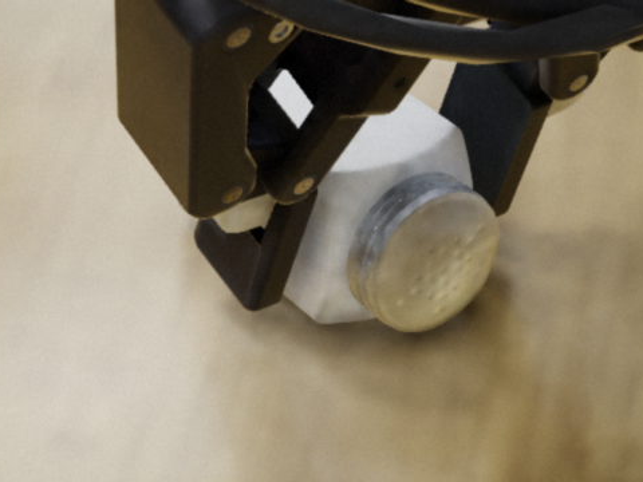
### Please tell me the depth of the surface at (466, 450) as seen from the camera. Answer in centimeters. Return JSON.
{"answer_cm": 59.5}

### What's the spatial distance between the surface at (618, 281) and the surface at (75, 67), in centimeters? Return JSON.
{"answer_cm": 14.5}

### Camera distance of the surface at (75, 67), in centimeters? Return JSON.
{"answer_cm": 71.9}

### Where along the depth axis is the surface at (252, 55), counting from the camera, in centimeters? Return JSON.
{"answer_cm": 54.1}

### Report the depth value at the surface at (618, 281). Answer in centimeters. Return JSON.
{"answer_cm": 64.5}

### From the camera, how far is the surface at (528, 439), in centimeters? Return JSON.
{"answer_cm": 59.8}

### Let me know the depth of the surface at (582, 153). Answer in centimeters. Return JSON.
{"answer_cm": 68.9}

